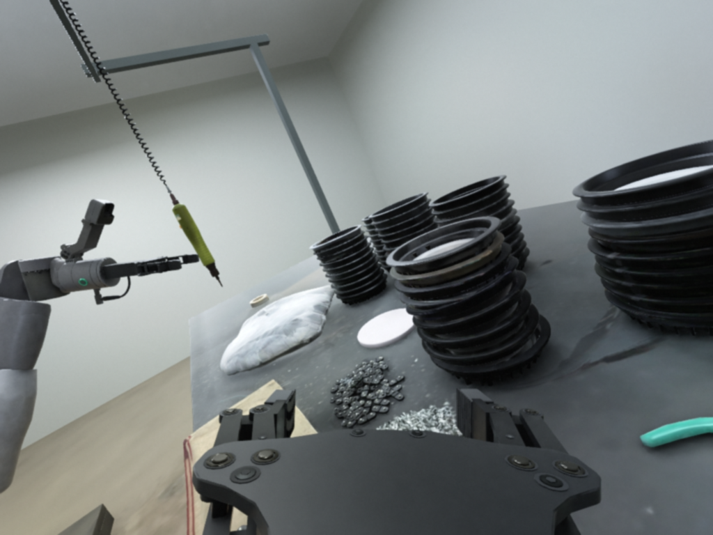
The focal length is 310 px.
<question>Now determine: the green handled pliers at <656, 439> or the flat white disc at <388, 325>, which is farther from the camera?</question>
<answer>the flat white disc</answer>
<question>Need depth of the spot at <266, 522> from the camera. In centimeters, please.</question>
<answer>about 5.2 cm</answer>
<question>Camera distance of the spot at <340, 294> (centimeters)?</question>
<answer>about 75.2 cm</answer>
<question>Which sits further from the lens, the spot at <21, 276> or the spot at <106, 65>?</question>
<answer>the spot at <106, 65></answer>
<question>Let me know the depth of the spot at <287, 467>. In centimeters, please.</question>
<answer>about 6.9 cm</answer>
<question>Estimate how far from the lens the spot at <223, 304> is. In centimeters, please.</question>
<answer>about 161.6 cm</answer>
